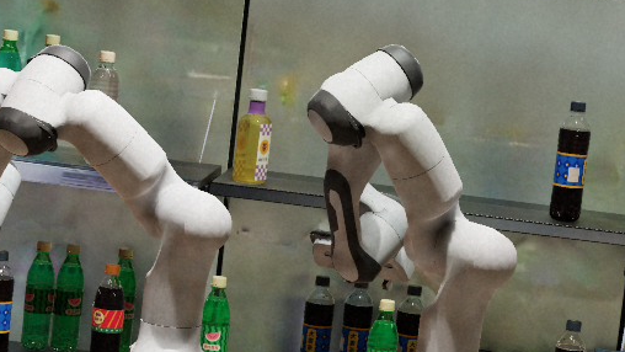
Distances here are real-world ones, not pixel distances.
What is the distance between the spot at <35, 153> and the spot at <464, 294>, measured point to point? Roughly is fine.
Straight line: 0.8 meters.
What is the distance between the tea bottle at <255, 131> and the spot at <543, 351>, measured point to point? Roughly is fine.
Straight line: 0.8 meters.
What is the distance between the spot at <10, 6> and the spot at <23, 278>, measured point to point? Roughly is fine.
Straight line: 0.6 meters.
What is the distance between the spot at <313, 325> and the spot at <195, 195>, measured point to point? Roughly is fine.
Straight line: 0.9 meters.
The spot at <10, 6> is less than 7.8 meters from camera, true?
Yes
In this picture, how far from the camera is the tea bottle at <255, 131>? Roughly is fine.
Around 4.5 meters.
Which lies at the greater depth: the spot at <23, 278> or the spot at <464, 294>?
The spot at <23, 278> sits farther back.
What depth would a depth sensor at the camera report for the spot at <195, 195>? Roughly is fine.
About 4.0 meters from the camera.
